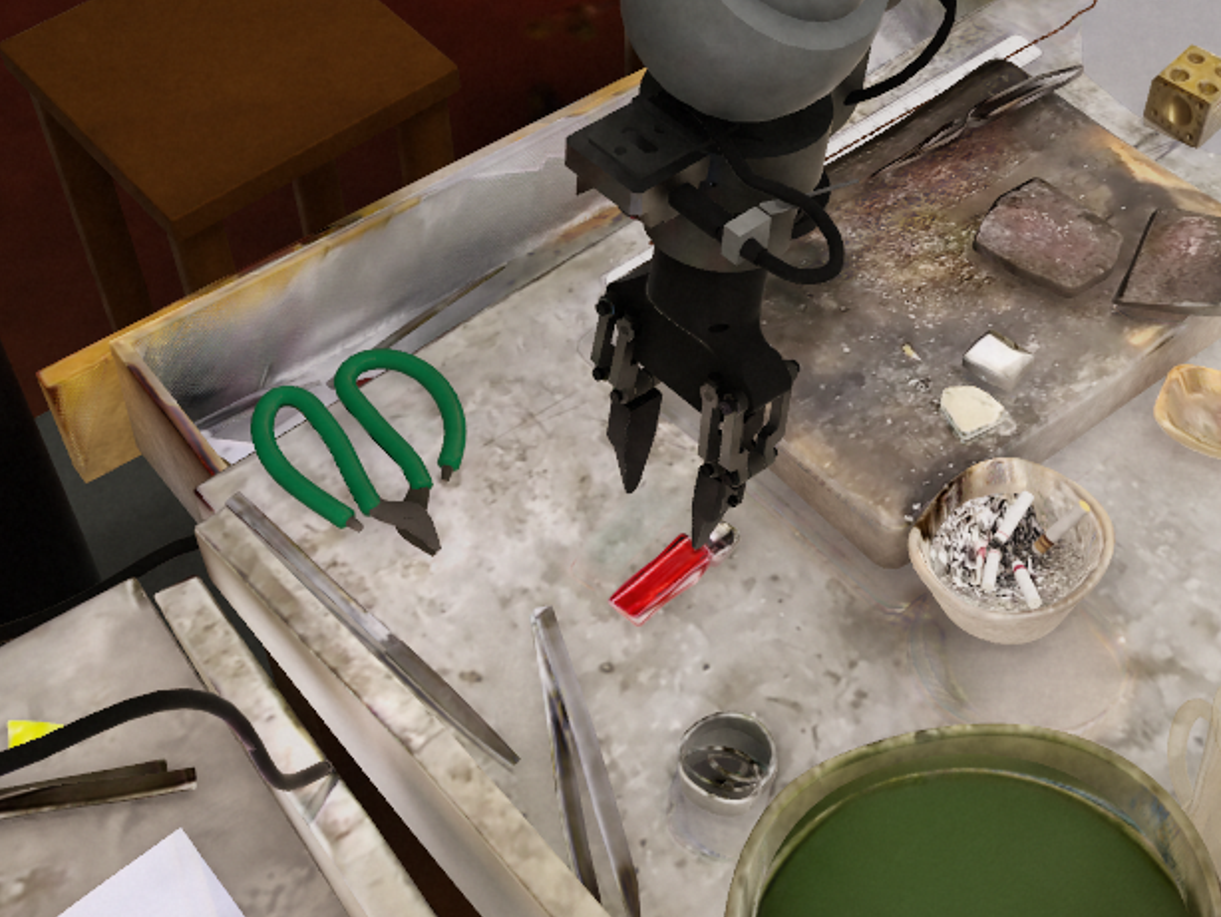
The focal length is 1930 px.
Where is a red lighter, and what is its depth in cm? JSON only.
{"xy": [671, 565], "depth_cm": 94.0}
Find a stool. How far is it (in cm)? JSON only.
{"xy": [191, 98], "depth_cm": 181.2}
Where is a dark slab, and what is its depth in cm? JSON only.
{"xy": [1052, 247], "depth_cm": 102.9}
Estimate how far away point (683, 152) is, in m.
0.707
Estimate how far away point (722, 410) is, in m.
0.807
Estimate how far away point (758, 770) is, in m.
0.864
